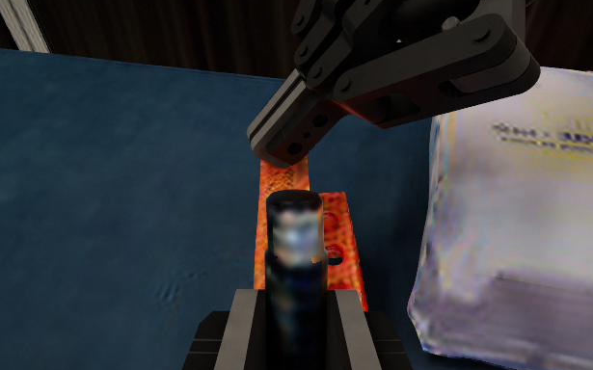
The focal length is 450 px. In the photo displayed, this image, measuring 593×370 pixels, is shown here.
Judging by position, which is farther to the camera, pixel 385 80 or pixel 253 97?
pixel 253 97

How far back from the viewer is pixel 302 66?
0.593 feet

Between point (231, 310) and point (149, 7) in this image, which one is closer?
point (231, 310)

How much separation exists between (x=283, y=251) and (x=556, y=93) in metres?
0.270

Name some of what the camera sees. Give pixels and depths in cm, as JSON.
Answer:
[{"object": "small black screwdriver", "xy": [302, 250], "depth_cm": 9.6}]

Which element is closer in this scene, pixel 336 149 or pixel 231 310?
pixel 231 310

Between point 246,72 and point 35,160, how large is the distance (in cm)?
28.4

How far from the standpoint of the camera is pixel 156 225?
295 mm

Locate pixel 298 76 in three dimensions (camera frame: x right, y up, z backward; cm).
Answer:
(0.1, 4.4, -17.9)

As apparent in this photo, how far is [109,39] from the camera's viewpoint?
630 mm

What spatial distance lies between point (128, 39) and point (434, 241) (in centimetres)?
54.4

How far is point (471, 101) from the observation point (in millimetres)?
140

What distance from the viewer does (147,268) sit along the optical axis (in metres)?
0.271

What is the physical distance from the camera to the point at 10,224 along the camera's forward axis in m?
0.298

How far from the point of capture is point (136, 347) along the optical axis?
23.5 cm

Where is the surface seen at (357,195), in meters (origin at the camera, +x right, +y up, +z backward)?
(0.043, -0.007, -0.312)

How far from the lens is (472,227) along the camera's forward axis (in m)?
0.218

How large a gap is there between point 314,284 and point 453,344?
0.151 meters
